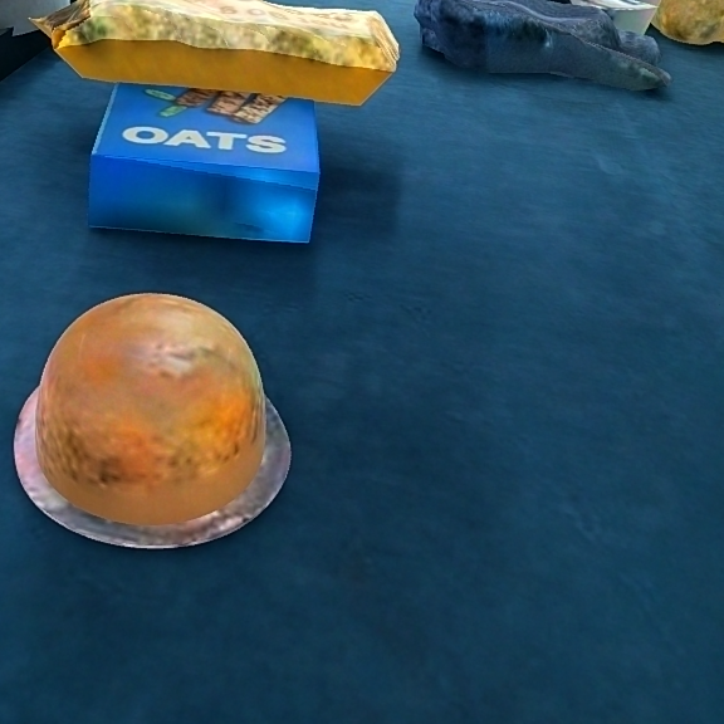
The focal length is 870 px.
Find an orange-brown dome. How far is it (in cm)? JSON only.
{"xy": [181, 463], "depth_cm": 25.2}
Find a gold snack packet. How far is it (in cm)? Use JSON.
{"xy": [259, 33], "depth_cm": 41.6}
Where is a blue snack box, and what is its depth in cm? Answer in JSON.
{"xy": [167, 186], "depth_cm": 37.8}
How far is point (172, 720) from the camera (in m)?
0.22
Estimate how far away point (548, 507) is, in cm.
28.9
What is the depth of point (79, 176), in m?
0.43
